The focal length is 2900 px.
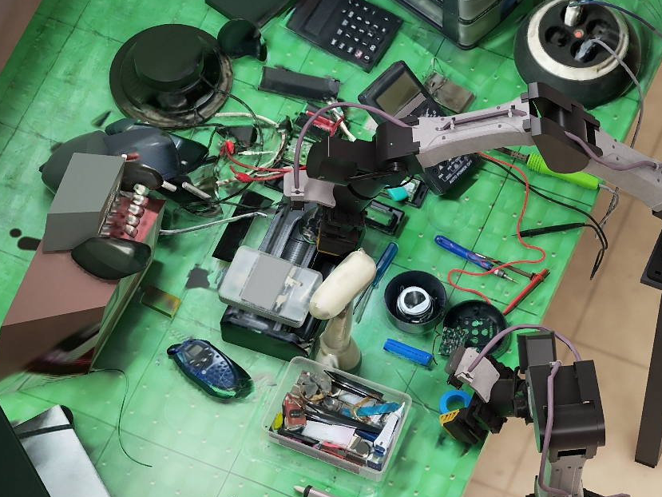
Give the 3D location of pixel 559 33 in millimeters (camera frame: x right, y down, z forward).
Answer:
(369, -347, 4690)

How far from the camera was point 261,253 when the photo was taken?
4446mm

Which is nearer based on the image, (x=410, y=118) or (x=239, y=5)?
(x=410, y=118)

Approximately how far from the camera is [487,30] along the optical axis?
15.577ft

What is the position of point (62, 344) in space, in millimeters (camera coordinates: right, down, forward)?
(-407, 146, 4393)

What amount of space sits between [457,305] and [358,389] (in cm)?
22.1

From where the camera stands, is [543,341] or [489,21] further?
[489,21]

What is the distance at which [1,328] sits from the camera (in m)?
4.337

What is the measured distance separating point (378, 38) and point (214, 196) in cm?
39.5

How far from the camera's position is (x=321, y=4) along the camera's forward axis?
476.2 centimetres

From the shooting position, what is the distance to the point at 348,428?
14.351 feet

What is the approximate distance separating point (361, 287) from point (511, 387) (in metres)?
0.270

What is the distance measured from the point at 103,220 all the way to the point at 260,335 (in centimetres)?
29.7

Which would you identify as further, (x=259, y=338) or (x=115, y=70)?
(x=115, y=70)

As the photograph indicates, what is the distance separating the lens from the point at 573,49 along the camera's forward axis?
4.674m

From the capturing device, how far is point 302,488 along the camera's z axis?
4.343m

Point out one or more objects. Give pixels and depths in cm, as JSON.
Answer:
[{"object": "black calculator", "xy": [319, 22], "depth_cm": 474.5}, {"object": "blue handheld radio", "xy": [229, 380], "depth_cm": 441.6}, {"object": "grey box", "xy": [96, 190], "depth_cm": 437.2}]

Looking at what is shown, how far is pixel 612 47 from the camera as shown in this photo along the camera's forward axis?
15.305ft
